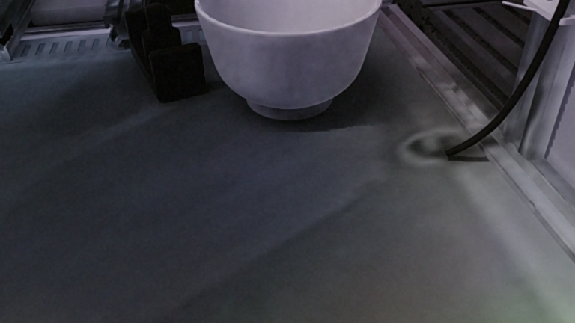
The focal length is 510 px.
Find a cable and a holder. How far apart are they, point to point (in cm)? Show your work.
Cable: pixel (474, 139), depth: about 28.6 cm
Holder: pixel (149, 47), depth: about 36.5 cm
Difference across the image: about 21.5 cm
Depth difference = 36.5 - 28.6 = 7.9 cm
Distance = sqrt(difference across the image^2 + depth difference^2) = sqrt(21.5^2 + 7.9^2) = 22.9 cm
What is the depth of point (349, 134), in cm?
32.3
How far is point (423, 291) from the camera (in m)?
0.227
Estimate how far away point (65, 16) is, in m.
0.479
